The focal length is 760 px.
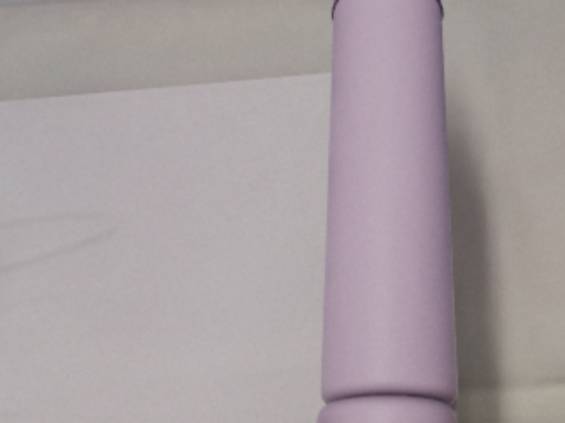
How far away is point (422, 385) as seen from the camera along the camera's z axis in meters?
0.108

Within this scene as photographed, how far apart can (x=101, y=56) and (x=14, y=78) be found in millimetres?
35

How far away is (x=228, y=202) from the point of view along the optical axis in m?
0.270

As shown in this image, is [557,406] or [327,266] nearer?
[327,266]

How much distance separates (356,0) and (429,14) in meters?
0.014

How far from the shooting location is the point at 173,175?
280 mm

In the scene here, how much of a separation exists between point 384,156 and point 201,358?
13.9cm

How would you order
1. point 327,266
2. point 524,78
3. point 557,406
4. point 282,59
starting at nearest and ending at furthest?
1. point 327,266
2. point 557,406
3. point 524,78
4. point 282,59

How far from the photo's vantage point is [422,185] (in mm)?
122

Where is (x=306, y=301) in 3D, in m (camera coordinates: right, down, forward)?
(0.008, 0.029, 0.246)

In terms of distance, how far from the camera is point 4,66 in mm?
323

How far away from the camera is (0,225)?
28.2 centimetres

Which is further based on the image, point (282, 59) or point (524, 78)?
point (282, 59)

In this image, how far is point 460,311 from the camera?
0.238m

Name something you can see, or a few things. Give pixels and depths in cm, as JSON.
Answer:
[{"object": "light purple tapered cylinder", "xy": [377, 289], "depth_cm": 11.4}]

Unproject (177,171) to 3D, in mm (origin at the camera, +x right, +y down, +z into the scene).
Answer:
(-37, -14, 280)

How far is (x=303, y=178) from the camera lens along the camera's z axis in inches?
10.58

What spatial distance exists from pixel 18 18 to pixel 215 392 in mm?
191
